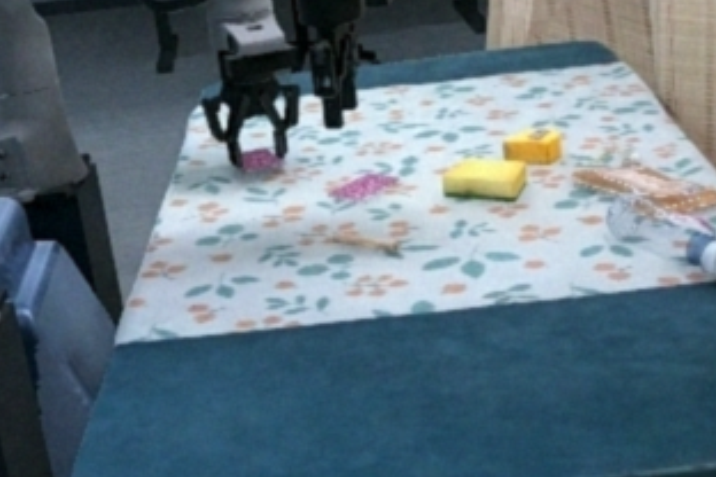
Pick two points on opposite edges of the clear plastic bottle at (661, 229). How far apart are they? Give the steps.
Real size ~ 5.0 cm
Edges: (652, 254), (669, 210)
Size in pixels = sqrt((669 - 652)**2 + (254 - 210)**2) = 47 px
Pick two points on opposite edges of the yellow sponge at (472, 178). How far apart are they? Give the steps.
Real size ~ 10.2 cm
Edges: (443, 177), (525, 182)
Size in pixels = sqrt((525 - 443)**2 + (182 - 177)**2) = 82 px
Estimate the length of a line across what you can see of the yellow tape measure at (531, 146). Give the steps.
Real size ~ 7.7 cm
Edges: (503, 146), (562, 146)
Size in pixels = 562 - 503 = 59 px
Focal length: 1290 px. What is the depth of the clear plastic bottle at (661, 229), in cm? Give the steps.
Depth = focal length * real size / size in pixels = 1290 * 5.0 / 47 = 137.2 cm
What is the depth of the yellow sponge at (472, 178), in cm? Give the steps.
Depth = focal length * real size / size in pixels = 1290 * 10.2 / 82 = 160.5 cm
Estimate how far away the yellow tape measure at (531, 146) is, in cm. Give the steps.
Depth = focal length * real size / size in pixels = 1290 * 7.7 / 59 = 168.4 cm
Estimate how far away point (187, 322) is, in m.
1.353
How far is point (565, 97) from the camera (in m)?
1.978
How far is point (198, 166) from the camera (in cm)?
185.1
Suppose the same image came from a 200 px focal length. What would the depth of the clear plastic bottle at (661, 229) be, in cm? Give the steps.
Depth = focal length * real size / size in pixels = 200 * 5.0 / 47 = 21.3 cm
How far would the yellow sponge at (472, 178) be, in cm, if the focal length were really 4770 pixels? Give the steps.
Depth = focal length * real size / size in pixels = 4770 * 10.2 / 82 = 593.3 cm
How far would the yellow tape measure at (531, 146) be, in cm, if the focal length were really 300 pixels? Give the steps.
Depth = focal length * real size / size in pixels = 300 * 7.7 / 59 = 39.2 cm
